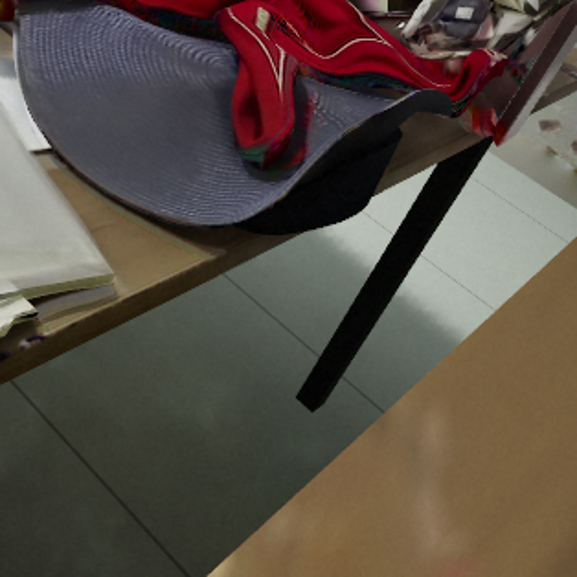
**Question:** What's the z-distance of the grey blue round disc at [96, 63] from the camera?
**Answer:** 23.7 in.

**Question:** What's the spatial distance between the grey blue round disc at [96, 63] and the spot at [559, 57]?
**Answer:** 18.4 in.

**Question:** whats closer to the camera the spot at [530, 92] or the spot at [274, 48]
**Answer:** The spot at [274, 48].

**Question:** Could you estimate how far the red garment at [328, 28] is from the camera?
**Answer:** 30.7 in.

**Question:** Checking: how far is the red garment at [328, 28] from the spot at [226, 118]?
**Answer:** 8.6 in.

